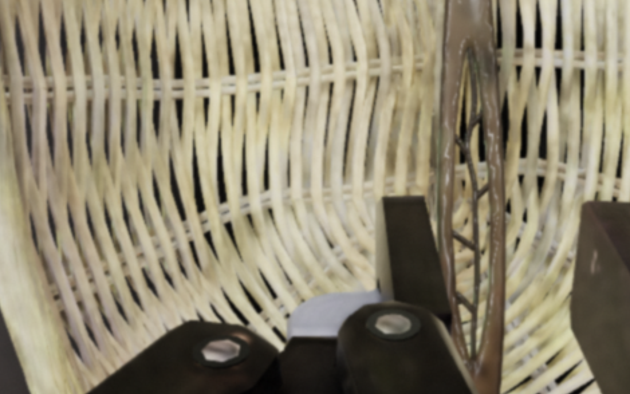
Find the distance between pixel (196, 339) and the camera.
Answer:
Estimated at 11.9 cm.
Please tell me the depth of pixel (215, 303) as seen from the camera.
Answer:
21.7 cm.
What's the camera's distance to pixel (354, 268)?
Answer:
That's 22.8 cm.
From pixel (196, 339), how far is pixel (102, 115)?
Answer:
Looks like 8.5 cm.
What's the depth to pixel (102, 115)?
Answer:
About 19.5 cm.
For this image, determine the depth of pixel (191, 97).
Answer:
About 22.1 cm from the camera.
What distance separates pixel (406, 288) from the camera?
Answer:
The camera is 13.6 cm from pixel (406, 288).
